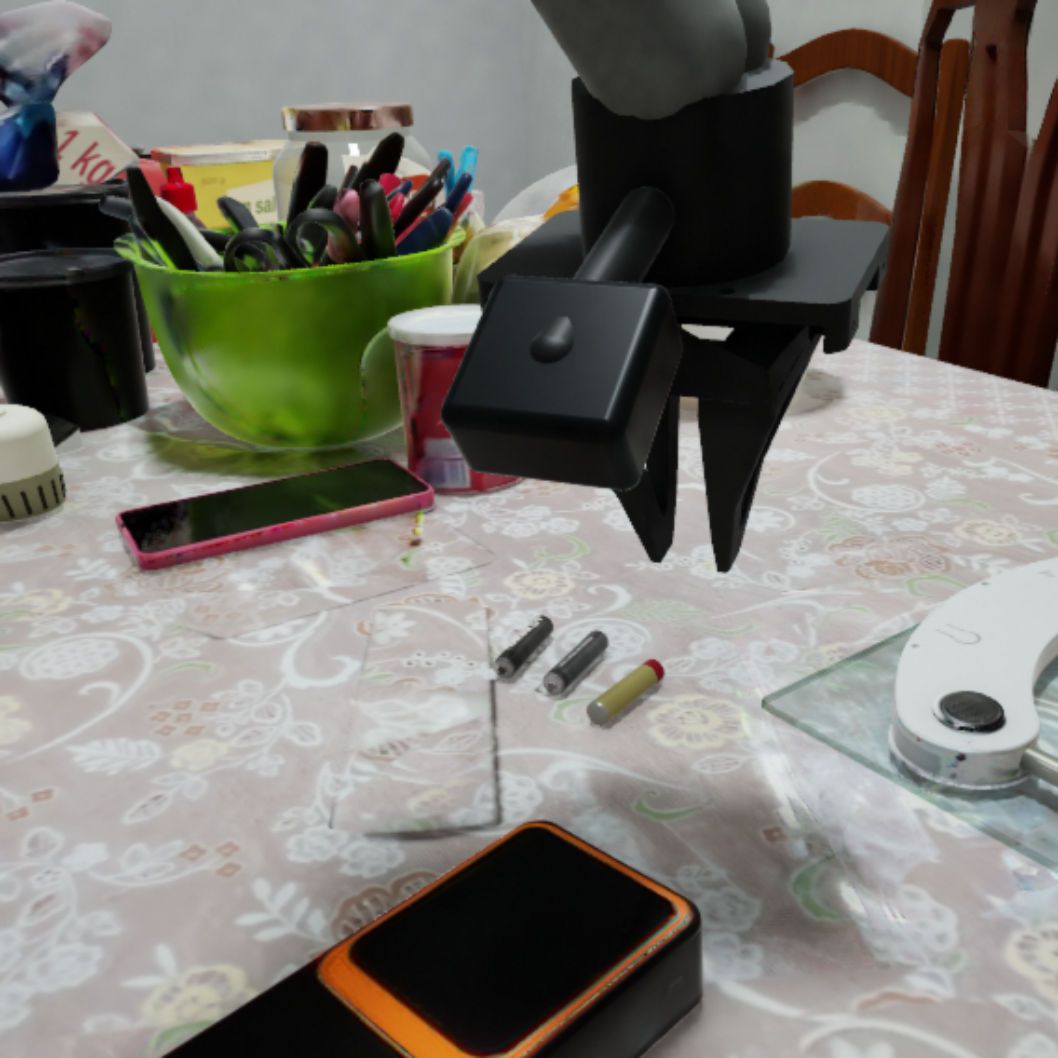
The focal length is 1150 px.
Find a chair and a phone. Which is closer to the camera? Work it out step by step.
Chair: pixel (1023, 179), depth ≈ 97.0 cm
Phone: pixel (267, 509), depth ≈ 64.8 cm
Compare the depths: 64.8 < 97.0
Answer: phone
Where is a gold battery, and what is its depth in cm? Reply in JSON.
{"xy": [613, 697], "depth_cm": 45.6}
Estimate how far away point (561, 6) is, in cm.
25.8
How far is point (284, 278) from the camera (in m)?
0.675
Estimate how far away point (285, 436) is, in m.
0.745
